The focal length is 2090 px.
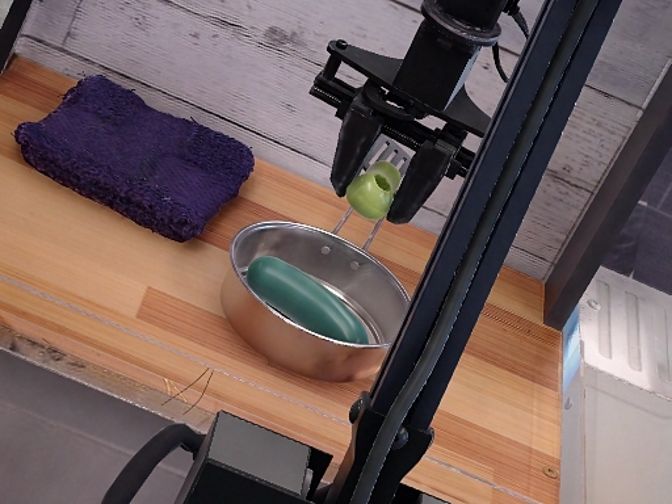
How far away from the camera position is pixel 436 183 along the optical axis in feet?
3.318

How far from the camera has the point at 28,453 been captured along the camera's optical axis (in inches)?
39.44

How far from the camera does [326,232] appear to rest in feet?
3.506

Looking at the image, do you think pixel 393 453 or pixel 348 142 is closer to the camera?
pixel 393 453

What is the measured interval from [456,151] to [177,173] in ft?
0.537

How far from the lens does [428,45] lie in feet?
3.237

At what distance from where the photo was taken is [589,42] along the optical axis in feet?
2.160

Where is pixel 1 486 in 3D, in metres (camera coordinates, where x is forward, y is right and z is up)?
(1.013, -0.162, -0.113)

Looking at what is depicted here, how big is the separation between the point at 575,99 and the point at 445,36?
0.326 m

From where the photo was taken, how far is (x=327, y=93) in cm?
101.9

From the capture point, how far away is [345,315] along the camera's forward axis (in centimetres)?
102.1

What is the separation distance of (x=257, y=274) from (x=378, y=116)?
9.9 cm

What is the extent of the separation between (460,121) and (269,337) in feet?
0.451

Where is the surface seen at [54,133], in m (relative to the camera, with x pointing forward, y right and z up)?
(1.069, -0.144, 0.061)

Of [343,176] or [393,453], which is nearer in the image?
[393,453]

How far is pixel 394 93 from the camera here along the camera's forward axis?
1.001 m

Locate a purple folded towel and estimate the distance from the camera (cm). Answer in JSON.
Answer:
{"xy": [160, 196], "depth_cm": 105.9}
